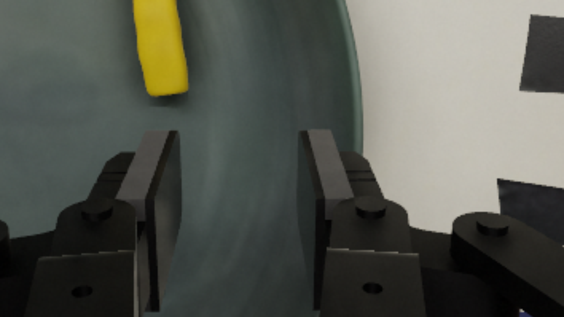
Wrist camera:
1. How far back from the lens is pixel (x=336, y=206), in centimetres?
12.1cm from the camera.
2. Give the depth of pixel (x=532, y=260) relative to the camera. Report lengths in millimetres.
106mm.
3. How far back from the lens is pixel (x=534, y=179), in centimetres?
Maybe 23.4cm.
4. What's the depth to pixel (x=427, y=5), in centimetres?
Close to 22.8cm.
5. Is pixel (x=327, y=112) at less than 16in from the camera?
Yes.
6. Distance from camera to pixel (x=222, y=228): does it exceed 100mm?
Yes.
